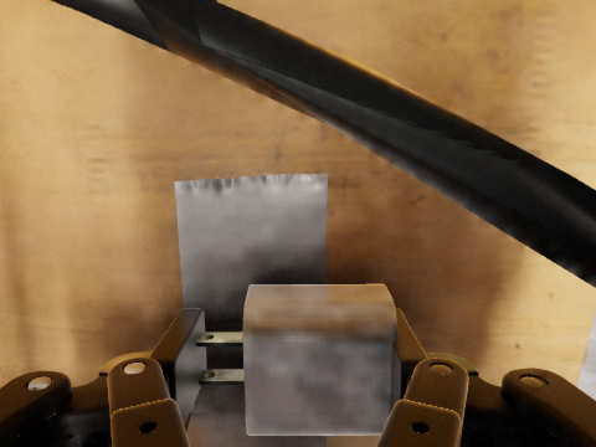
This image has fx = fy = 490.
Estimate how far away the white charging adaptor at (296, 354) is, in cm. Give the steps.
Actual size ~ 4.3 cm
Edges: (296, 284), (296, 435)
Size in pixels = 435 - 284 = 151 px
Depth = focal length * actual size / size in pixels = 490 * 4.3 / 151 = 14.0 cm
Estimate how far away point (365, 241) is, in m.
0.155
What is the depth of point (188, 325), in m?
0.140
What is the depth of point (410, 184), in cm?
15.0
